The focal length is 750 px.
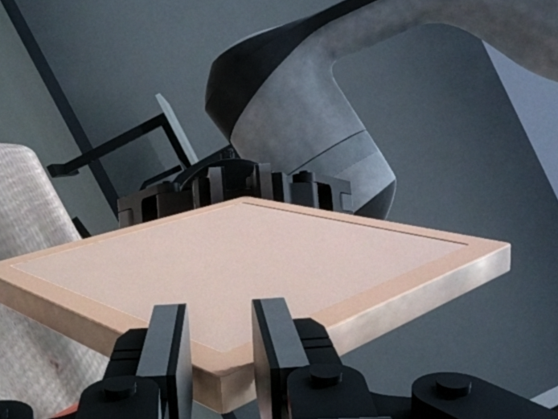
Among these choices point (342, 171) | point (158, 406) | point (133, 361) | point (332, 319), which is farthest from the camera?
point (342, 171)

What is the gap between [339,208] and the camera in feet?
1.292

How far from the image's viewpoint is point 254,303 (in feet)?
0.500

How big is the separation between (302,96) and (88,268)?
349 mm

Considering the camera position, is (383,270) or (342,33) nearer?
(383,270)

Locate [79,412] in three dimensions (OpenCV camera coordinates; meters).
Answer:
(-0.029, 0.030, 0.107)

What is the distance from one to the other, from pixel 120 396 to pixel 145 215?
0.272 metres

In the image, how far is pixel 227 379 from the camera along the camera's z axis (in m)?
0.157

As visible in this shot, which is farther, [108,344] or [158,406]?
[108,344]

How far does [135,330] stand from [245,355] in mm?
28

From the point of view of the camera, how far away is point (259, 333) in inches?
5.57

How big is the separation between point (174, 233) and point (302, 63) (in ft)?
1.057

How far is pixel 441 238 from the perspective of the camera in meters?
0.247

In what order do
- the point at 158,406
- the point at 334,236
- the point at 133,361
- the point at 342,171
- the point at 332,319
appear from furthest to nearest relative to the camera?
the point at 342,171 > the point at 334,236 > the point at 332,319 > the point at 133,361 > the point at 158,406

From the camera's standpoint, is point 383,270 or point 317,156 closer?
point 383,270

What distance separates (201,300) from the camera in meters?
0.201

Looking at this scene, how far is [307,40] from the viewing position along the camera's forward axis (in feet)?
1.859

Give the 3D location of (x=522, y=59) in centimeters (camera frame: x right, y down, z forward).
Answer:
(18.1, -11.1, 57.1)

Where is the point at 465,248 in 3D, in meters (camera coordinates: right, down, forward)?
(0.057, 0.012, 0.235)

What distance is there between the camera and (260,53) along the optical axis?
1.825ft

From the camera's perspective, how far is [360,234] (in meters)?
0.257

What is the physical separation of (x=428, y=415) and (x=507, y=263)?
14.0 cm

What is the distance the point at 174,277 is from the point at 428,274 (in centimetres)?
7.3
